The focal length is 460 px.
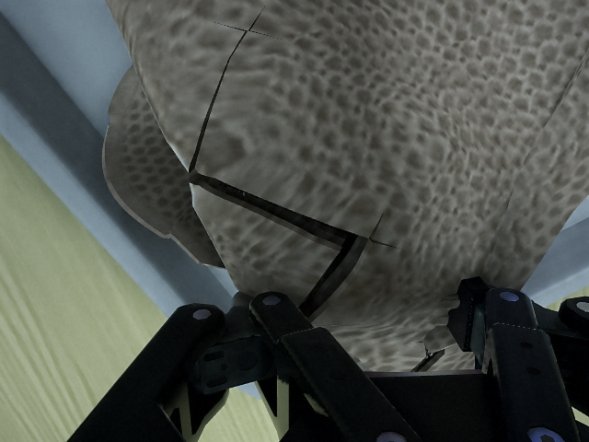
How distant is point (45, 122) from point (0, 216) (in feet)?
0.175

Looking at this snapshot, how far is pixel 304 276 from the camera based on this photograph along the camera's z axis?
4.86 inches

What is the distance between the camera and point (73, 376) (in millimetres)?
212

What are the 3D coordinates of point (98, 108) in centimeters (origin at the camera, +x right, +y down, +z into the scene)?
(-6.9, -3.9, 15.9)

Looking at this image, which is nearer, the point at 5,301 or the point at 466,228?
the point at 466,228

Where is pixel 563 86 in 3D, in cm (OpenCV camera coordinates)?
(7.2, -3.6, 12.3)

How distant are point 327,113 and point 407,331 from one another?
0.276ft

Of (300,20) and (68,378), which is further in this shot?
(68,378)

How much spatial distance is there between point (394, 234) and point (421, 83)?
0.039 meters

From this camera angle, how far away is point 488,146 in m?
0.124

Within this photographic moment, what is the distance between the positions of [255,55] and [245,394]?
6.83 inches

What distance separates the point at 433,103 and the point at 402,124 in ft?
0.037

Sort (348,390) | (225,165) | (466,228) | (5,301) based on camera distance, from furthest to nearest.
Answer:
(5,301) → (466,228) → (225,165) → (348,390)

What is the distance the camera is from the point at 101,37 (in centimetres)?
15.0

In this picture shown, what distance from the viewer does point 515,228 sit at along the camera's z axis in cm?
13.5

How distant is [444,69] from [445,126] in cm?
1.5

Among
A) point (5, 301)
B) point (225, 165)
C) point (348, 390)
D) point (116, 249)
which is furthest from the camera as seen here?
point (5, 301)

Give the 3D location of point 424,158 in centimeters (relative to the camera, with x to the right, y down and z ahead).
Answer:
(3.4, -1.6, 11.7)

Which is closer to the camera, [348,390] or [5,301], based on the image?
[348,390]

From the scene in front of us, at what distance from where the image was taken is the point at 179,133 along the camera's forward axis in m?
0.107

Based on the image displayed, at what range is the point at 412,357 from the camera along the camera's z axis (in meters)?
0.157

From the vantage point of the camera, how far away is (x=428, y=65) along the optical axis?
0.118 metres

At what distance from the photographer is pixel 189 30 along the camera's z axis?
0.321ft
